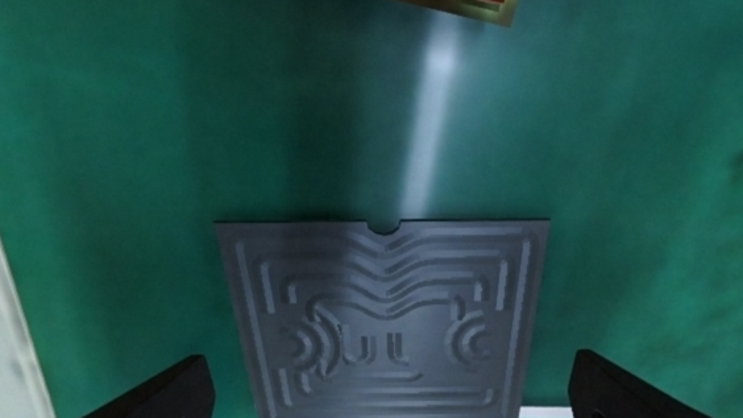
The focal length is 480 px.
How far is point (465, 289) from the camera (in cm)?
12.4
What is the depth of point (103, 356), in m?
0.14
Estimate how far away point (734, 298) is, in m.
0.13
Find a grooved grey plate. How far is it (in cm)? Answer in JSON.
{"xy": [461, 305], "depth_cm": 12.7}
